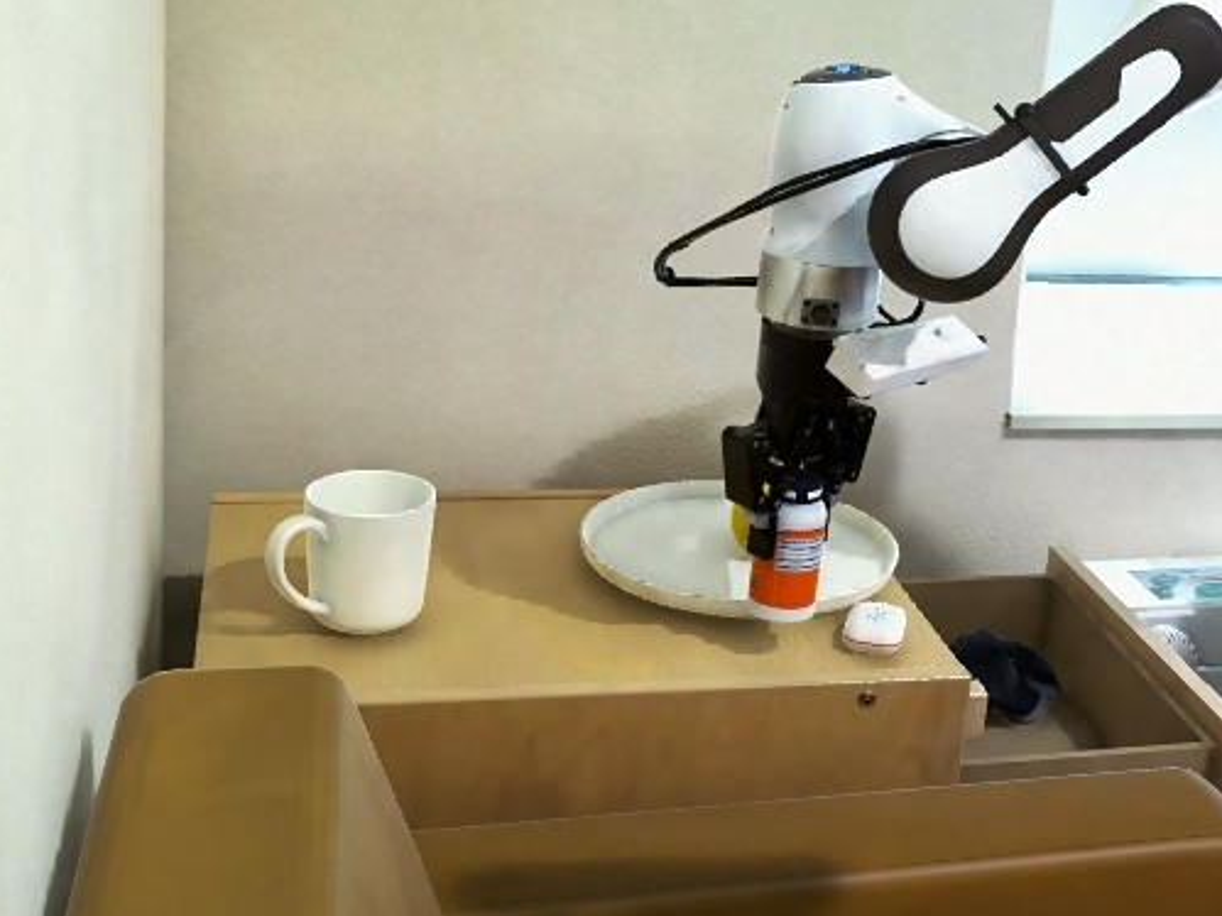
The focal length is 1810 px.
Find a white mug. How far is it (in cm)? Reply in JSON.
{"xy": [366, 562], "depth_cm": 127.1}
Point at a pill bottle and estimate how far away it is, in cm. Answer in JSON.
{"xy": [794, 562], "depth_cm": 130.4}
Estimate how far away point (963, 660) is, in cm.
161.6
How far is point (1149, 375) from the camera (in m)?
2.031
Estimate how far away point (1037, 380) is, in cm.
196.9
